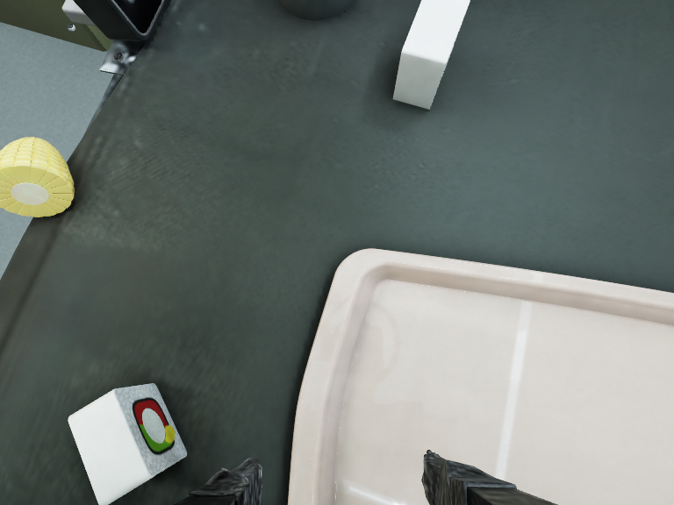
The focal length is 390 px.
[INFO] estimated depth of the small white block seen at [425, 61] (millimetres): 187
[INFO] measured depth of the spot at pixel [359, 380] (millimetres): 181
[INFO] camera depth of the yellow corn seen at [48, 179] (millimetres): 185
